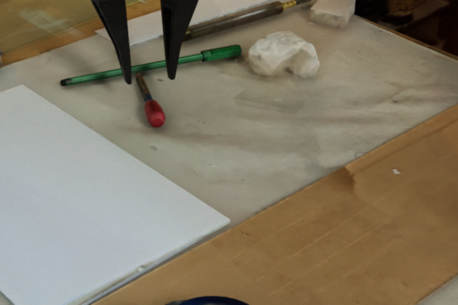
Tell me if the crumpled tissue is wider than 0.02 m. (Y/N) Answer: Y
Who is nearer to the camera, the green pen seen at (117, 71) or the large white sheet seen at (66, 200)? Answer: large white sheet
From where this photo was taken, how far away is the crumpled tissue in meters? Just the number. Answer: 0.894
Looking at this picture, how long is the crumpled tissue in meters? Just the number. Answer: 0.059
